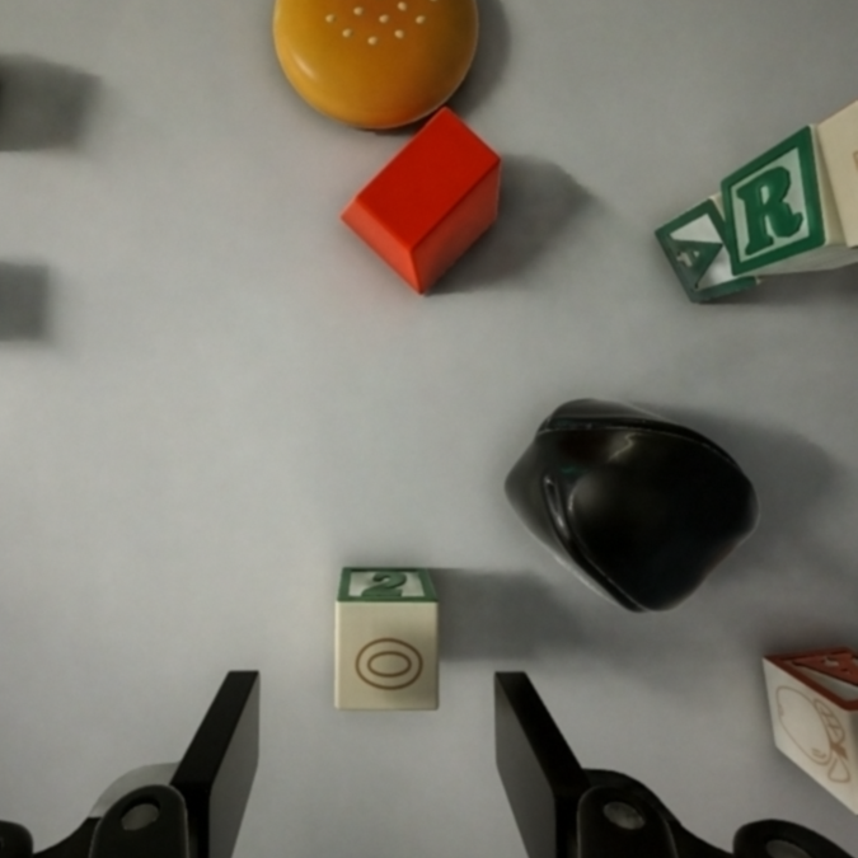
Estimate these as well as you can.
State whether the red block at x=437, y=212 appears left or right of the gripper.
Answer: Right
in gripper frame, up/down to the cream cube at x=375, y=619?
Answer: Up 1.1 cm
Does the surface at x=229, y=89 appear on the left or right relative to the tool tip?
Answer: Left
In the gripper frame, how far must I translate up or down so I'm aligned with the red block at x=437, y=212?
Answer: Up 12.8 cm
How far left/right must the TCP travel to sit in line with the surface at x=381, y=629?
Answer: Right 0.2 cm
